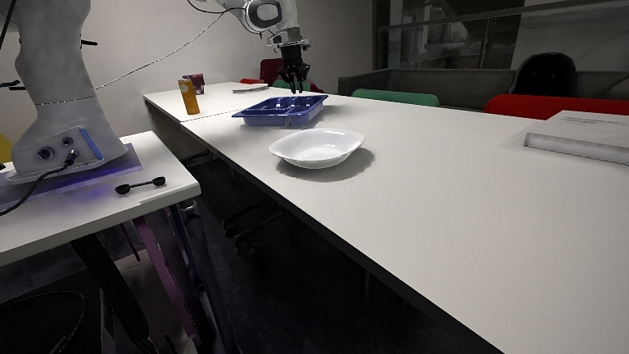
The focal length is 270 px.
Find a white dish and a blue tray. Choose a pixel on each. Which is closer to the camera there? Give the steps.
White dish: at (315, 156), depth ≈ 64.8 cm
Blue tray: at (267, 112), depth ≈ 99.5 cm
Comparison: 64.8 < 99.5
Closer: white dish
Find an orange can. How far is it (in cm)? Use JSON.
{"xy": [186, 89], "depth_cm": 120.8}
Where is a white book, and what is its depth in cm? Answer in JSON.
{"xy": [609, 136], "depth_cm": 52.3}
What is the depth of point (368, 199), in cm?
45.9
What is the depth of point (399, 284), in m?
0.31
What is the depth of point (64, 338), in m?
0.65
